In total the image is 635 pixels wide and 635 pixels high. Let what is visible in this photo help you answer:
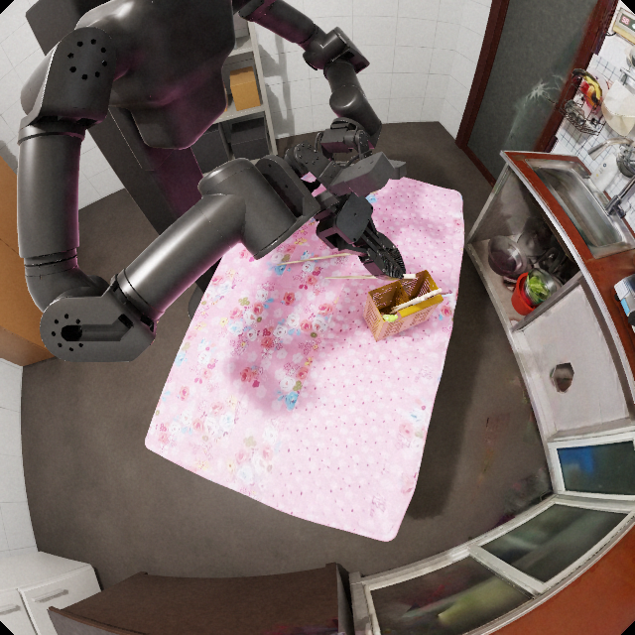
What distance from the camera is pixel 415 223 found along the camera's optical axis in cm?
86.1

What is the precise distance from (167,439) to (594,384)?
1572mm

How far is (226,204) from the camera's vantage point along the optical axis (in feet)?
1.055

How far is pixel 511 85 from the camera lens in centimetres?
125.5

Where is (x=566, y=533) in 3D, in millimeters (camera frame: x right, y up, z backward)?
(934, -811, -649)

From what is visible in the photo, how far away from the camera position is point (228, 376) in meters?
0.707

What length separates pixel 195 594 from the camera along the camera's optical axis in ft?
2.682

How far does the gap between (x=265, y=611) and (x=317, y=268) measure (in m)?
1.177

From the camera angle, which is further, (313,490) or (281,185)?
(313,490)

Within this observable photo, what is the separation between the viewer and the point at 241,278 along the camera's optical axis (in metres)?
0.815

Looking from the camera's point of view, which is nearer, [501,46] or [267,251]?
[267,251]

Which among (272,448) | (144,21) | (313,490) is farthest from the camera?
(272,448)

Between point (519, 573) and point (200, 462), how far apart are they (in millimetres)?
1062

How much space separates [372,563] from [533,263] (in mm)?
1874

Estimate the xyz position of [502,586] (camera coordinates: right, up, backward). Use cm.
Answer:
(61.1, -88.9, -57.7)

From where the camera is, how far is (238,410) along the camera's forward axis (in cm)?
67.4

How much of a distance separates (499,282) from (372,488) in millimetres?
1399

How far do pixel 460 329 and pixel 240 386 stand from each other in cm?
123.6

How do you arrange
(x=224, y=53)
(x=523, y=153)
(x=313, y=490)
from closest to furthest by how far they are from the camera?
(x=224, y=53) → (x=313, y=490) → (x=523, y=153)

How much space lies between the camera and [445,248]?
0.821 meters

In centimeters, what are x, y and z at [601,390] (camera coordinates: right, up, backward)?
(118.7, -30.5, -84.0)

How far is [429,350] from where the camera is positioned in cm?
70.6

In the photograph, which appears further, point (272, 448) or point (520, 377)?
point (520, 377)
